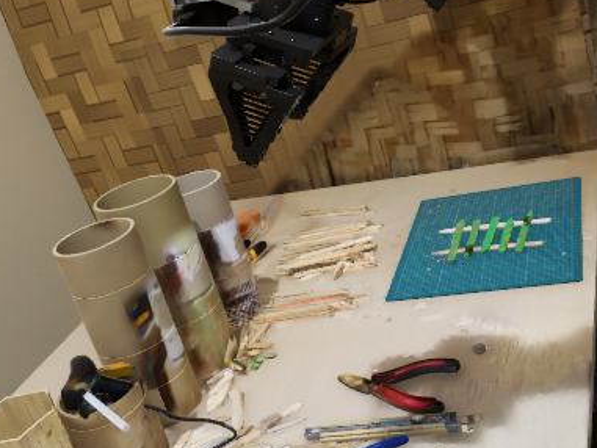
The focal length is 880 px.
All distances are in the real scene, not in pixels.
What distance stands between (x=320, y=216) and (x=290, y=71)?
63.0 centimetres

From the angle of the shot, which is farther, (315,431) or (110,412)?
(315,431)

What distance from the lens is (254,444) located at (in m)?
0.837

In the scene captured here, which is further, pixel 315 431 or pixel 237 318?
pixel 237 318

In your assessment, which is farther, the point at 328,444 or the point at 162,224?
the point at 162,224

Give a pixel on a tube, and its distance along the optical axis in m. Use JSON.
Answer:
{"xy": [123, 290], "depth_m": 0.849}

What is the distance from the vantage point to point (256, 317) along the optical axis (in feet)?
3.544

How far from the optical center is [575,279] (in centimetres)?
96.4

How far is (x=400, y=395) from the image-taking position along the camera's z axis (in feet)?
2.719

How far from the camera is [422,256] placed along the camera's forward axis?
3.674 ft

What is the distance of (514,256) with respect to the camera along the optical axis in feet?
3.453

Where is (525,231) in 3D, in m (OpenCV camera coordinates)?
(0.279, 0.009, 1.097)

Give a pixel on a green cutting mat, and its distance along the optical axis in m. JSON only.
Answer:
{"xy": [419, 284], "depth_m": 1.051}

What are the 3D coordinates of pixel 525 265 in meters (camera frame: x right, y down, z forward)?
(0.261, 0.048, 1.024)

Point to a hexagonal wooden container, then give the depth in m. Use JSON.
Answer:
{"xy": [27, 440], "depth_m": 0.749}

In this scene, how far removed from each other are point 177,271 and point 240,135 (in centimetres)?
32.5

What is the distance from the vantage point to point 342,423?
81.9cm

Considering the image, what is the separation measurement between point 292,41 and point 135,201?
0.439m

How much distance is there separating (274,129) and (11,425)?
414 mm

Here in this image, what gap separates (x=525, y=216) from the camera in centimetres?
113.4
